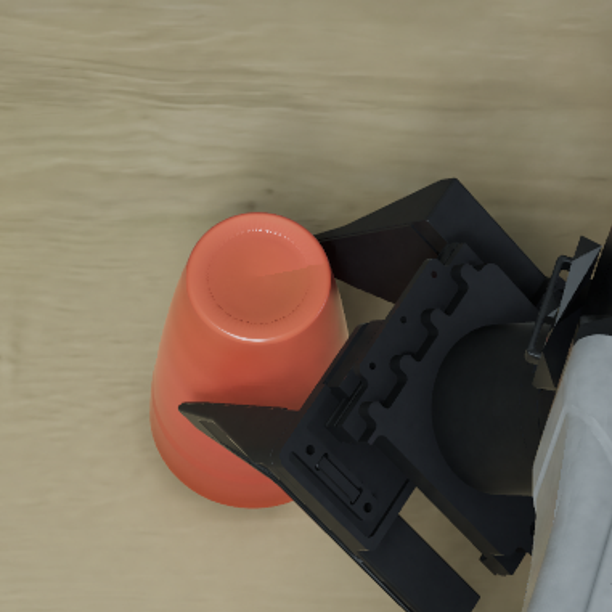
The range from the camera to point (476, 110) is 41 inches.
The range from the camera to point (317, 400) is 32 inches.
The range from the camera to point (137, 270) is 40 inches.
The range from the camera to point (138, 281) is 40 inches.
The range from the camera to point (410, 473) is 32 inches.
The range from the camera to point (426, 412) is 32 inches.
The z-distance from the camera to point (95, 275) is 40 inches.
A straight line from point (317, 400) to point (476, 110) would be 10 inches long.
